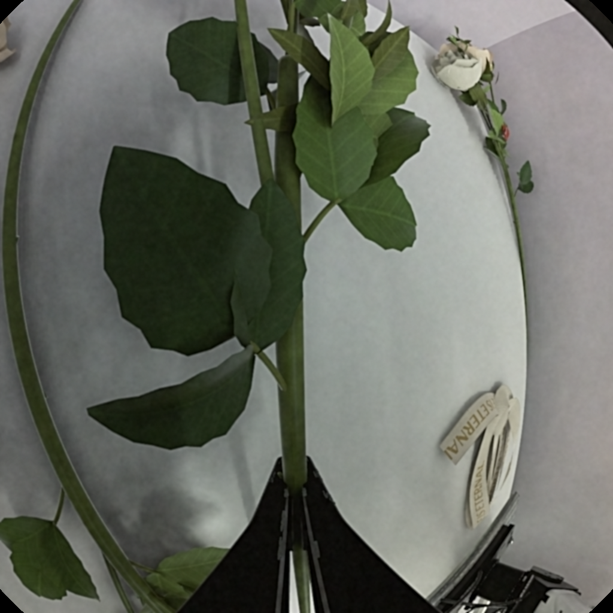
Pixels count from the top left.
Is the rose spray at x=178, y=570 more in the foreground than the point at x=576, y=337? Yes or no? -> yes
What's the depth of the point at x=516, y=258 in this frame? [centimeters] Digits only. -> 30
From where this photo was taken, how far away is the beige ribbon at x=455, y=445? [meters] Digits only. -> 0.18
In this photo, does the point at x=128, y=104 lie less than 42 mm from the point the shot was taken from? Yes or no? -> no
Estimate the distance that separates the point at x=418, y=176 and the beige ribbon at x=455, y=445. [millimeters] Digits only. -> 200
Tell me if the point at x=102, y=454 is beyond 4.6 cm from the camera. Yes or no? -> yes
